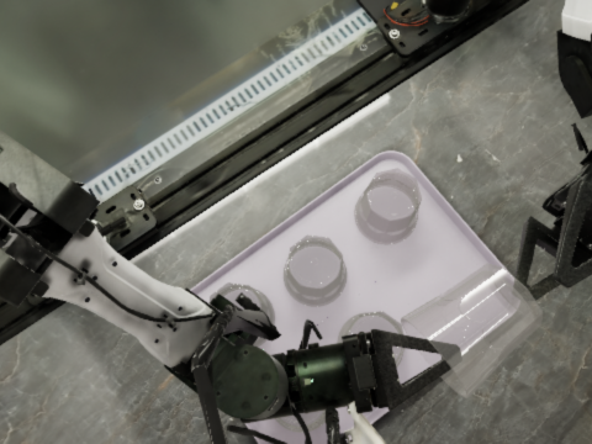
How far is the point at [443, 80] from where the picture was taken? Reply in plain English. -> The point at [443, 80] sits about 34.9 inches away.
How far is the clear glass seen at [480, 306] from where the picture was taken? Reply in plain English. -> The clear glass seen at [480, 306] sits about 20.1 inches away.
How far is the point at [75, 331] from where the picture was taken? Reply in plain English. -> The point at [75, 331] sits about 31.9 inches away.
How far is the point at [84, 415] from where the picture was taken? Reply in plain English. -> The point at [84, 415] sits about 30.8 inches away.
